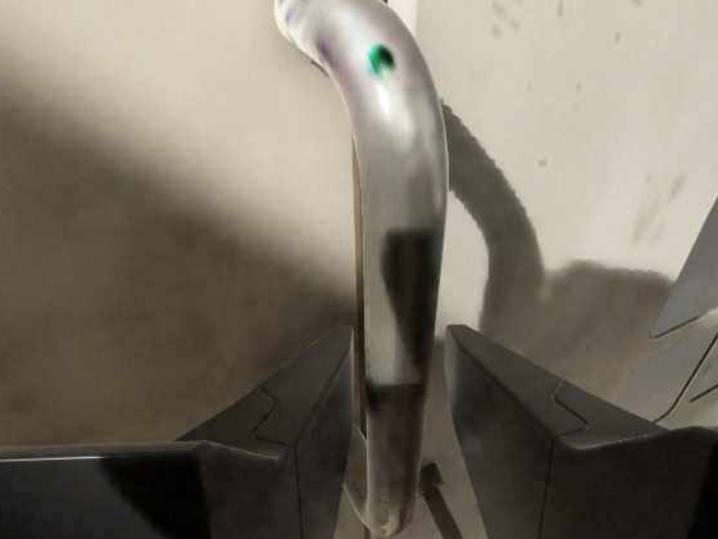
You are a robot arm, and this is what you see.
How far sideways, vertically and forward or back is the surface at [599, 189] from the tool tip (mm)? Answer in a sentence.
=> Travel 62 millimetres right, 26 millimetres up and 45 millimetres forward.
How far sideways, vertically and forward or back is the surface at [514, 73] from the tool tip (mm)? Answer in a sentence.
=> Travel 26 millimetres right, 57 millimetres up and 17 millimetres forward.
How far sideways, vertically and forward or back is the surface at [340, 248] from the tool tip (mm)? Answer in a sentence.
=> Travel 13 millimetres left, 20 millimetres up and 11 millimetres forward.
